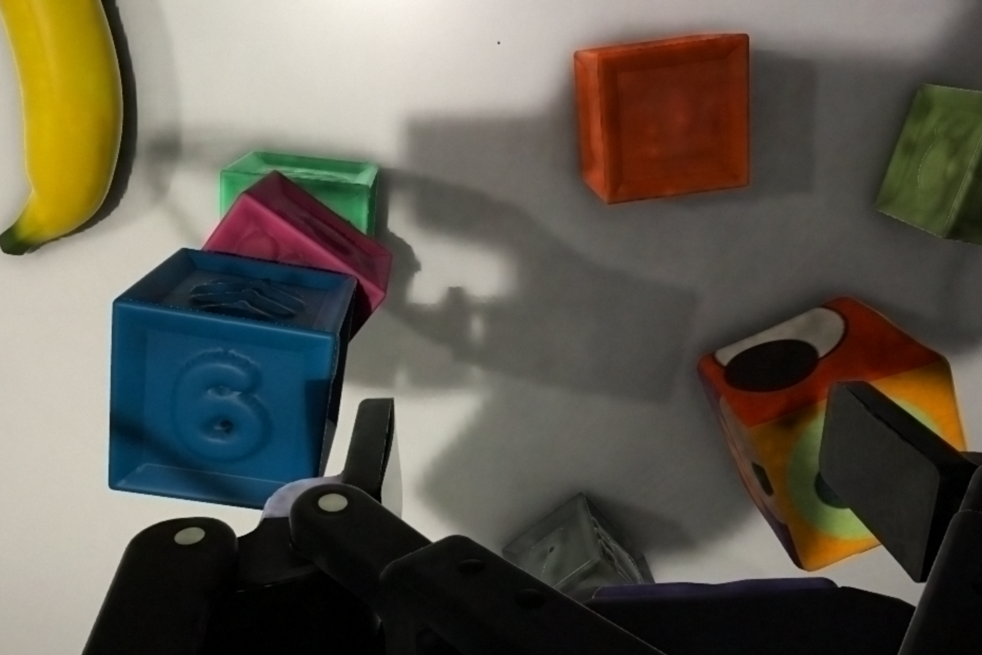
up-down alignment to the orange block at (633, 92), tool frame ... up: 5.7 cm
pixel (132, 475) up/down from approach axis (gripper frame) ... down: 3.3 cm
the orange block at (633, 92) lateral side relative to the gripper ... right
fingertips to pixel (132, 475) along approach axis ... 3.1 cm
